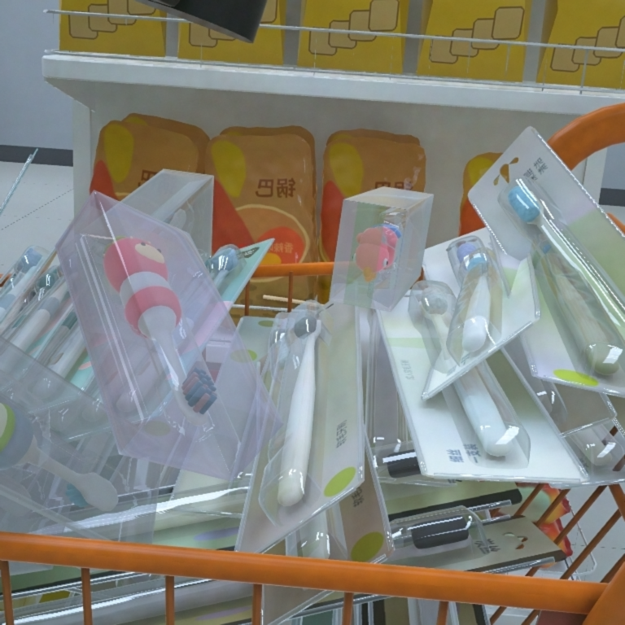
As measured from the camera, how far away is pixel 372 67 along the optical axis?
1.313 m

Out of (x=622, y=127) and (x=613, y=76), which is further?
(x=613, y=76)

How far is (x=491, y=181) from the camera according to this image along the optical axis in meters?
0.523

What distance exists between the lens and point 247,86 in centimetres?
124.5

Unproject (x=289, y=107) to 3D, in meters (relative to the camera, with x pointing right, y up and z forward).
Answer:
(-0.039, 0.345, 1.526)

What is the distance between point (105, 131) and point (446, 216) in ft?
1.943

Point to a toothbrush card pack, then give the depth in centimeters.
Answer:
[290,482], 29.7 centimeters

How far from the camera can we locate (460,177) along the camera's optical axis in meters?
1.547

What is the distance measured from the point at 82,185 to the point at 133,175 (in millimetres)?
268

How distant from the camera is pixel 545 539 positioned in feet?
1.179

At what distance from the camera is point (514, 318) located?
357 millimetres

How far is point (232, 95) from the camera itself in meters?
1.524

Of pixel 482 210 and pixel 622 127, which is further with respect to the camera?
pixel 622 127

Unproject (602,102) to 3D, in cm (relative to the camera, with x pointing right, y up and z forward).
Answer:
(39.4, 28.4, 122.9)

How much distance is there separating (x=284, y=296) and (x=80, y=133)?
501mm

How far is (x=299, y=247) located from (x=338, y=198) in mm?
95

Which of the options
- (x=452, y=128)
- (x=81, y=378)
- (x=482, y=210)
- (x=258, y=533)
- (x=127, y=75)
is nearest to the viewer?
(x=258, y=533)

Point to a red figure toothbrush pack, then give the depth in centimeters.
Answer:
[190,413], 30.0 centimeters

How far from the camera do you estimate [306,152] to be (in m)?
1.321
